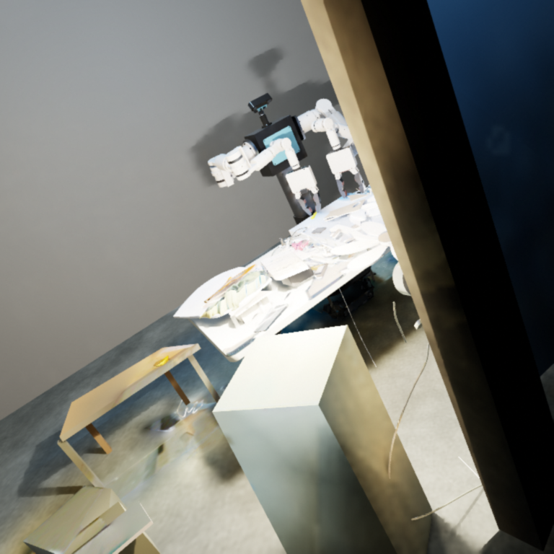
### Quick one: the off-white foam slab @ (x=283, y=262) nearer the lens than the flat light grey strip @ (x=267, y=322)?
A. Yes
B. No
B. No

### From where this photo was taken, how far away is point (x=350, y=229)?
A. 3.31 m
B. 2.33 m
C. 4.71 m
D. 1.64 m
B. 2.33 m

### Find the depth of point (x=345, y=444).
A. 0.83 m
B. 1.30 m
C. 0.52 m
B. 1.30 m

